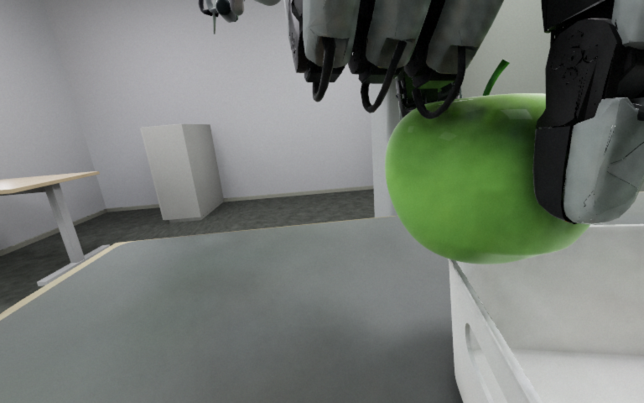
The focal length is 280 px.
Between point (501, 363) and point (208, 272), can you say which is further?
point (208, 272)

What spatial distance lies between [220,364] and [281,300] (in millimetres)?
85

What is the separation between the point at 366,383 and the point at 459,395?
5.8 cm

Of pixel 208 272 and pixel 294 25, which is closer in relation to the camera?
pixel 294 25

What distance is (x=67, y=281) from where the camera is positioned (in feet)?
1.215

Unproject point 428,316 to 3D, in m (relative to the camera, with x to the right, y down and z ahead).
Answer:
(0.095, 0.103, 0.248)

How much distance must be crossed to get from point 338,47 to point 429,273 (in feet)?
0.956

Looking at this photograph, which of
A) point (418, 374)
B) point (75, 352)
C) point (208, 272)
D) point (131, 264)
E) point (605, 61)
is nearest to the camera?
point (605, 61)

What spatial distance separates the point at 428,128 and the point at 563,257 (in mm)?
164

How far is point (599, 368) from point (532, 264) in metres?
0.078

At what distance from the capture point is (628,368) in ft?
0.595

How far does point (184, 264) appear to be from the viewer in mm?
390

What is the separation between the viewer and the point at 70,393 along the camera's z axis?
202mm

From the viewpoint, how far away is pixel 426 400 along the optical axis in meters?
0.175

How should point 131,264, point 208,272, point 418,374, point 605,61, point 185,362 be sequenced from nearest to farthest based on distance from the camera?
point 605,61, point 418,374, point 185,362, point 208,272, point 131,264

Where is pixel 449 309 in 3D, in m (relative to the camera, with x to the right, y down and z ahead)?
(0.118, 0.099, 0.255)

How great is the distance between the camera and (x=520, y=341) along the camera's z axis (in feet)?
0.652

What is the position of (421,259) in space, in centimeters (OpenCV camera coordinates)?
(12.6, 7.3, 35.0)

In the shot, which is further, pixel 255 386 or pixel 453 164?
pixel 255 386

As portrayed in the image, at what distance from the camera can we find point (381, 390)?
0.602 ft

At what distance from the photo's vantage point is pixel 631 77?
0.203 feet

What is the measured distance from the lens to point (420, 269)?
1.072ft

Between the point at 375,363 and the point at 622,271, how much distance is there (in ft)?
0.578
